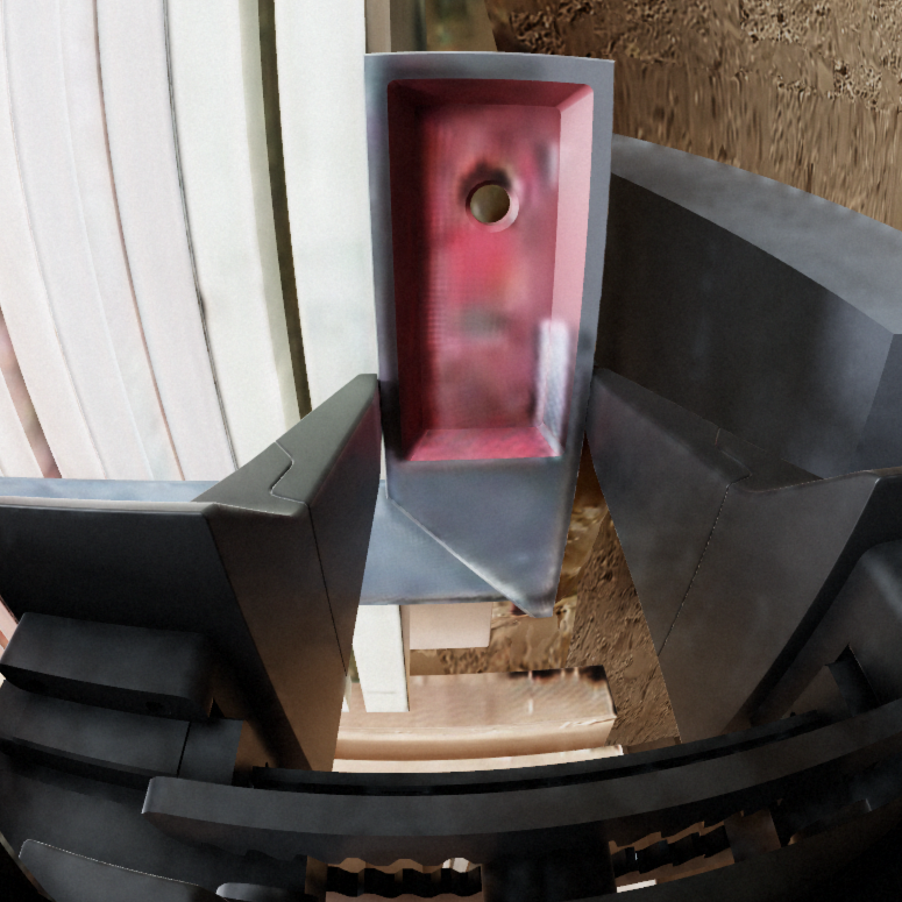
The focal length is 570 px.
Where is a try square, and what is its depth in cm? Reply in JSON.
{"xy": [474, 490], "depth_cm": 11.9}
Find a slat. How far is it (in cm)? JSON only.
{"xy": [127, 212], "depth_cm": 9.3}
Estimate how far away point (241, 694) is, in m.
0.051
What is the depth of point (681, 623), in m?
0.075
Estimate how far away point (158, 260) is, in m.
0.099
